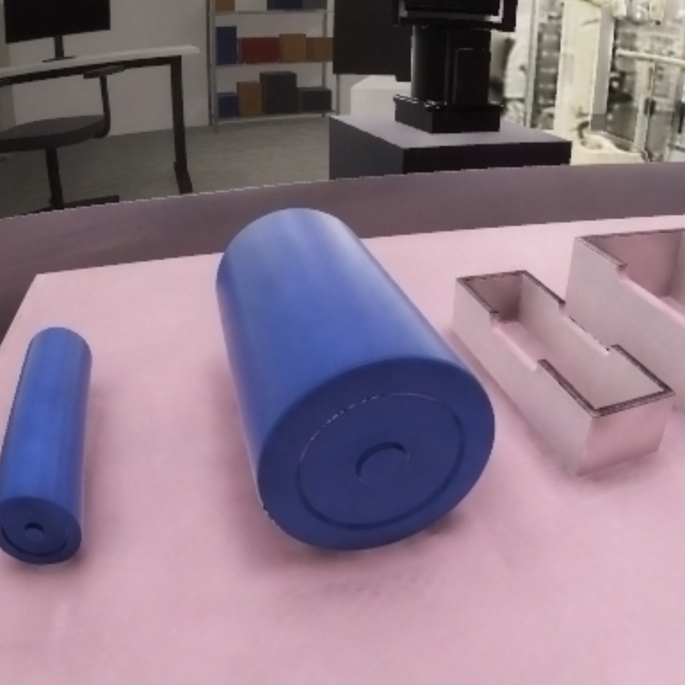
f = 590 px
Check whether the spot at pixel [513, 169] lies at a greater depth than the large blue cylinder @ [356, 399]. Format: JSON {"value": true}
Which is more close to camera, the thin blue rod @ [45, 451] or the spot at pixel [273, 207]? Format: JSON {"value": "thin blue rod @ [45, 451]"}
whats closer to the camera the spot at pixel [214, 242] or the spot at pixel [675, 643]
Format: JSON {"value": "spot at pixel [675, 643]"}
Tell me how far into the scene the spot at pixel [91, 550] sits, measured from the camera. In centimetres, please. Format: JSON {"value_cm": 8.1}
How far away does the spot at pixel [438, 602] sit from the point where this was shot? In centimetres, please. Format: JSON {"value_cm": 7.4}
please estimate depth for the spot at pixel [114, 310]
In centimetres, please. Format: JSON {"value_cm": 14.8}
